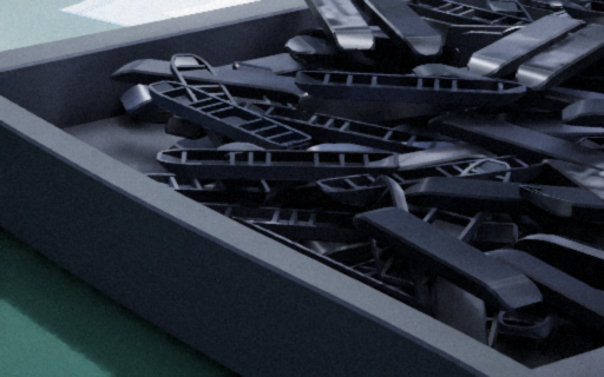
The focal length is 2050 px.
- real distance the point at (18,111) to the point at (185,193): 5.1cm
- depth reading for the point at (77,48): 59.2cm
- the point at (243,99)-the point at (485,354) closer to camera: The point at (485,354)
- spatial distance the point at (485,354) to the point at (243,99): 18.3cm
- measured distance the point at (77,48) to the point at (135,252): 11.6cm
